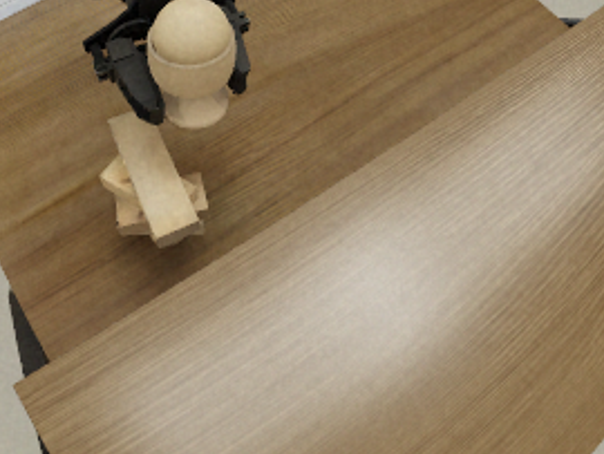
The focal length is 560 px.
The spot at pixel (142, 126) has a depth from the camera of 36 cm.
The nearer to the camera, of the wooden cup located at (184, 92) and the rectangular block located at (142, 153), is the wooden cup.
Measured point to point, the wooden ball located at (177, 36) and the spot at pixel (265, 191) are 20 cm apart.
Along the camera's viewing axis, the wooden ball located at (177, 36) is 26 cm out.
